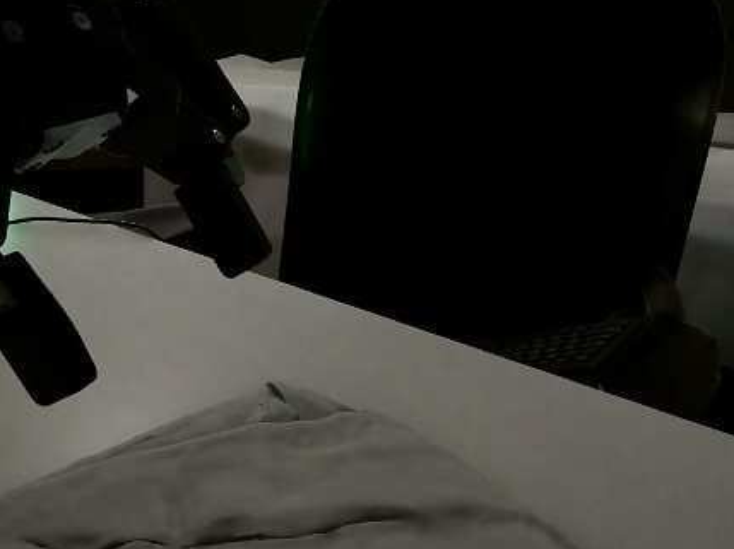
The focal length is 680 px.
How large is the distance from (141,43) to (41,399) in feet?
0.44

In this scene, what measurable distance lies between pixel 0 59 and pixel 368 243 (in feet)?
2.65

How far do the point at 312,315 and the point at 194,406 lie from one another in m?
0.15

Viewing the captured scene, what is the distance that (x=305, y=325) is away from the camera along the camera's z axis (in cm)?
47.2

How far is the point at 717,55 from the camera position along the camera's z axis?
0.84 meters

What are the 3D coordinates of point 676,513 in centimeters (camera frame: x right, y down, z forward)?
(14.9, 11.7, 33.5)

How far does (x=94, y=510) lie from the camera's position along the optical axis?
23.8cm

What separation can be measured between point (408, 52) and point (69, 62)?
2.510 feet

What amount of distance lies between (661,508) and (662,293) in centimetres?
50.2

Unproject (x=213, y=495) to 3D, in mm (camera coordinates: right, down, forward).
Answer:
(-61, 87, 254)

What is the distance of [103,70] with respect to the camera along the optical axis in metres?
0.20

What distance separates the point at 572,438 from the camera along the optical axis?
0.39 meters

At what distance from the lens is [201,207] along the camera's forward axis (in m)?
0.24

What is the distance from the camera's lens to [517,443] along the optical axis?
0.37m

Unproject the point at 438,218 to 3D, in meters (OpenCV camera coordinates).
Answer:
(0.093, -0.073, 0.929)

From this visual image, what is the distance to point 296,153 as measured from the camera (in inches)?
39.67

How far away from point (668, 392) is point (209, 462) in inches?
18.01

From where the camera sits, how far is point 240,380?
0.39m
